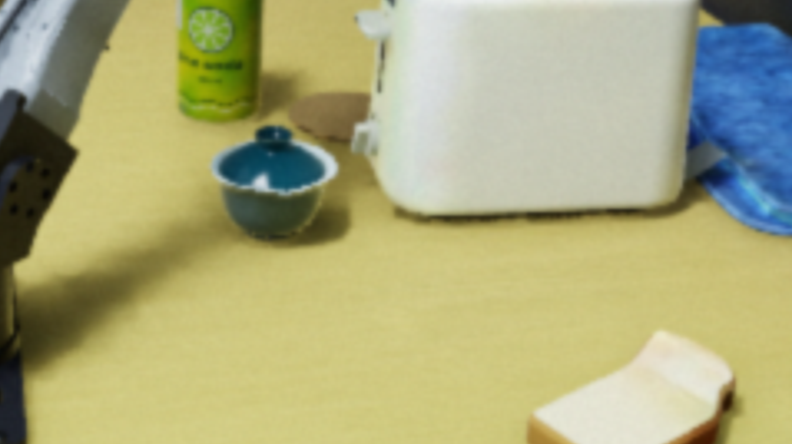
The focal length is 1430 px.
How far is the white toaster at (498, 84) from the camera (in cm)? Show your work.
Real size ≈ 22.8 cm
Edges: (371, 84), (691, 84)
Apparent size = 691 − 371 = 320 px
Depth = focal length × real size / apparent size = 1430 × 22.8 / 320 = 101.9 cm
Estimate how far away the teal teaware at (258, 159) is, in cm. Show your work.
Real size ≈ 6.7 cm
Edges: (222, 159), (320, 159)
Apparent size = 320 − 222 = 98 px
Depth = focal length × real size / apparent size = 1430 × 6.7 / 98 = 97.8 cm
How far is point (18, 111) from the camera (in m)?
0.764
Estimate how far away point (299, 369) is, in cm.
83.3
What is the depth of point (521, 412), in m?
0.805
